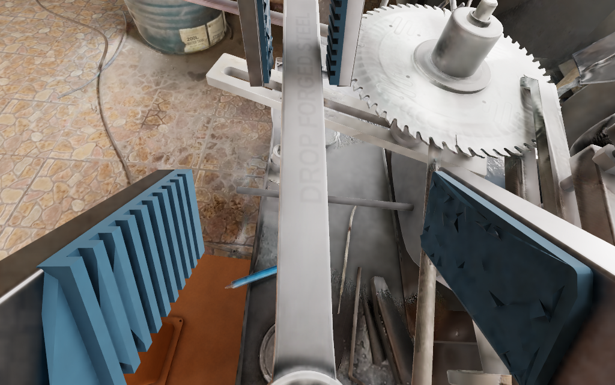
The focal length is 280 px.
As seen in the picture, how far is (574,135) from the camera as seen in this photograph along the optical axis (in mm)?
302

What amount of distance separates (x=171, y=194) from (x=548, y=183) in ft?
0.767

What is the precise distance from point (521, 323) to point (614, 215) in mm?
163

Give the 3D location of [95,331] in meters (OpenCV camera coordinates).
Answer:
(-0.028, 0.019, 0.038)

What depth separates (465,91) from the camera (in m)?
0.252

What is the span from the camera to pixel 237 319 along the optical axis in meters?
0.833

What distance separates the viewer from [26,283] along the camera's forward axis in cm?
3.2

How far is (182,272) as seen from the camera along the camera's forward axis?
0.065 metres

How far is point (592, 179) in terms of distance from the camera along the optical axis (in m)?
0.162

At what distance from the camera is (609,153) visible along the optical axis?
15.9 cm

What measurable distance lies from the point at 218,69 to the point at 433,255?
37.9cm

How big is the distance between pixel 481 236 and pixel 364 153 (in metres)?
0.527

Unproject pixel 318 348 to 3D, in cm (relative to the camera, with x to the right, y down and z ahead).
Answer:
(0.3, 4.5, 8.2)

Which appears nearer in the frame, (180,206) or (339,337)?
(180,206)

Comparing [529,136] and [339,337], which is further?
[339,337]

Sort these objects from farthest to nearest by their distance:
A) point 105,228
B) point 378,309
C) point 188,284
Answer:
1. point 188,284
2. point 378,309
3. point 105,228

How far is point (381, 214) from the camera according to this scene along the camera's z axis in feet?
1.655
